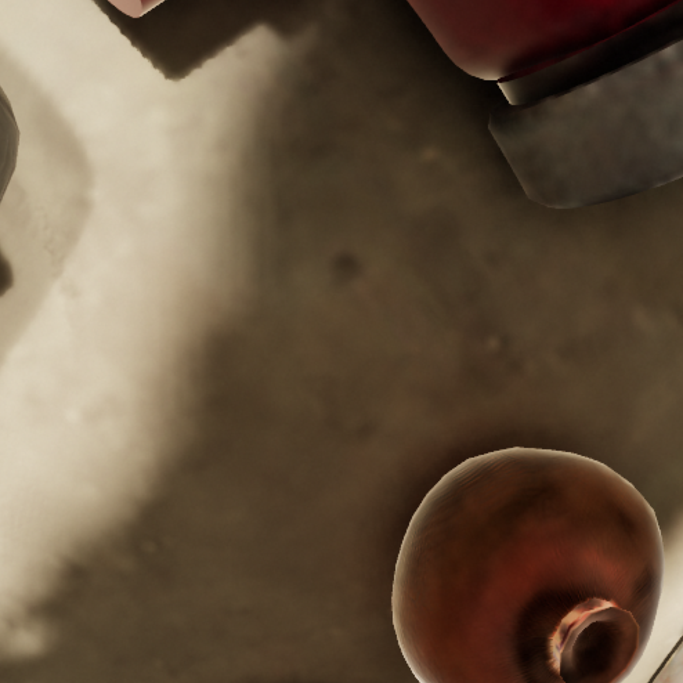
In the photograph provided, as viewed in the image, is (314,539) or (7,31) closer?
(7,31)

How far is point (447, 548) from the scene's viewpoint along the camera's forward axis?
88 millimetres

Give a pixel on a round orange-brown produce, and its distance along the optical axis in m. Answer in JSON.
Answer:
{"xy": [531, 578], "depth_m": 0.082}

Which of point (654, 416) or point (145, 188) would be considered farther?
point (654, 416)

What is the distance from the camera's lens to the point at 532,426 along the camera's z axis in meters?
0.12

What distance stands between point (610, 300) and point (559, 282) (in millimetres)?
13

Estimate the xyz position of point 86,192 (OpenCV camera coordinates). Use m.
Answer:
(-0.043, -0.027, 0.096)

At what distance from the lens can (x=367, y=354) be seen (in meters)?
0.11

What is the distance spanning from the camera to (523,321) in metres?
0.11

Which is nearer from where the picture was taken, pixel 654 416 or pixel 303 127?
pixel 303 127

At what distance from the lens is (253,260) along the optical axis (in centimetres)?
10.3

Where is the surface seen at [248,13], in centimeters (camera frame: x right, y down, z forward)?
(-1.4, -5.8, 9.5)

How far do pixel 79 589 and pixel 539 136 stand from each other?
0.12 m

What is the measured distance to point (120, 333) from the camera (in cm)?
10.2

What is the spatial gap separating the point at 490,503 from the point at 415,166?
0.190 feet

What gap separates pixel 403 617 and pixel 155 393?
0.06 meters

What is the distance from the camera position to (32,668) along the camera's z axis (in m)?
0.11

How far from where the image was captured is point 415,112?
10.3 cm
